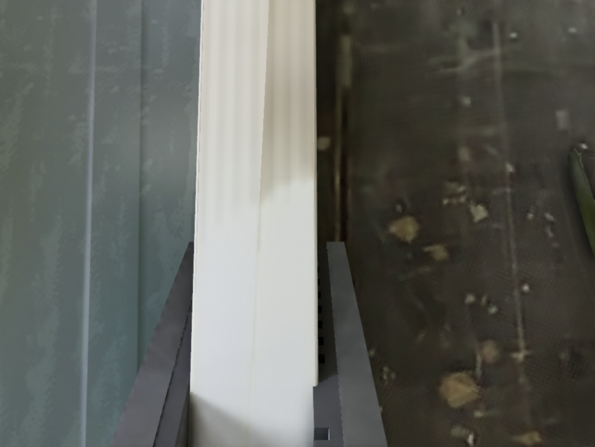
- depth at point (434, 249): 8.4 in
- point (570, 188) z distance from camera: 8.6 in
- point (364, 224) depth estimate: 8.5 in
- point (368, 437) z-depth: 2.9 in
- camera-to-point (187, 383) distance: 3.3 in
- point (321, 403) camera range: 3.1 in
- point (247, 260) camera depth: 3.3 in
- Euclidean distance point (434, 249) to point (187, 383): 5.9 in
